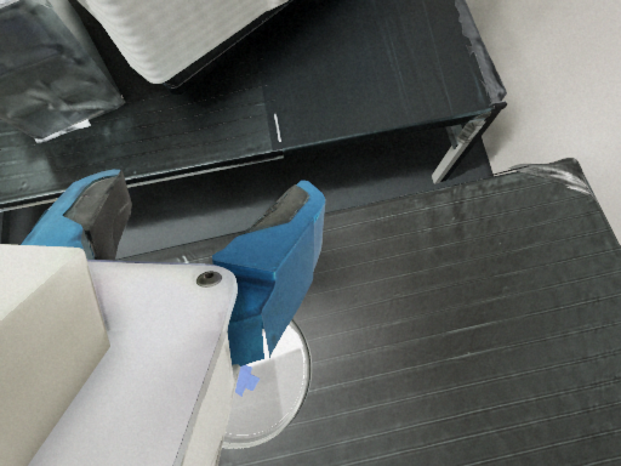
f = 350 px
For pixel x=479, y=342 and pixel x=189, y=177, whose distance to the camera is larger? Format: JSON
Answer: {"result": "pixel x=189, y=177"}
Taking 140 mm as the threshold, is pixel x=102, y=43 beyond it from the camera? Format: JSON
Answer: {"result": true}
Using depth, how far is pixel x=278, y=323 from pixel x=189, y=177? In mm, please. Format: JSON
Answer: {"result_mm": 393}
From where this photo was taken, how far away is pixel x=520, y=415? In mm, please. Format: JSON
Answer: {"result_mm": 232}
